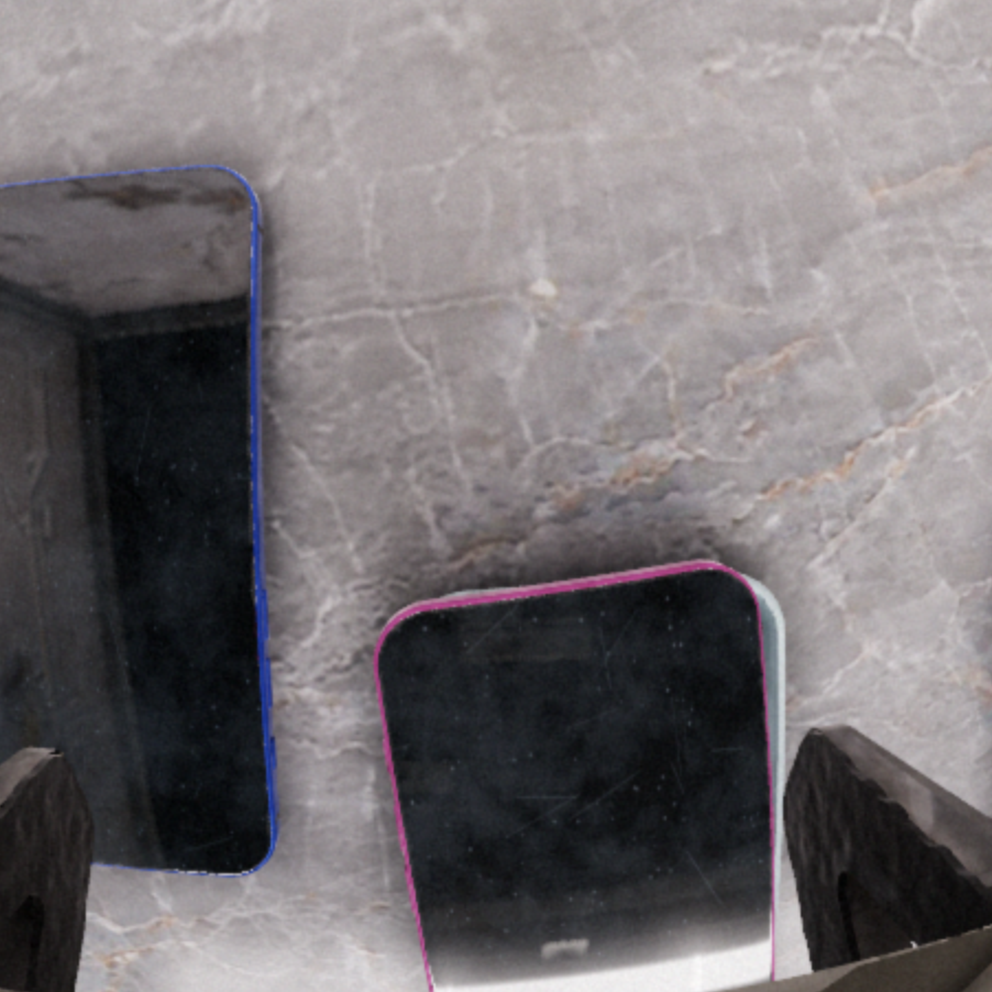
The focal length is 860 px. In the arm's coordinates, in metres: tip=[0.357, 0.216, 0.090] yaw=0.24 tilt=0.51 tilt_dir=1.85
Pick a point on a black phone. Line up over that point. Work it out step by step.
Black phone: pixel (51, 313)
Where the gripper would land: (441, 689)
Error right in the image ≈ -0.078 m
Error up in the image ≈ 0.073 m
Image right, in the arm's axes = (cos(yaw), sin(yaw)) = (cos(0.24), sin(0.24)) = (0.971, 0.238)
Image up, in the arm's axes = (-sin(yaw), cos(yaw)) = (-0.238, 0.971)
Move = error right × image right + error up × image up = -0.078 × (0.971, 0.238) + 0.073 × (-0.238, 0.971) = (-0.093, 0.052) m
New position = tip + move = (0.357, 0.216) + (-0.093, 0.052) = (0.264, 0.268) m
Distance to move = √((-0.093)² + 0.052²) = 0.107 m
Lined up to begin with (within 0.02 m)? 0.107 ≥ 0.02, so no
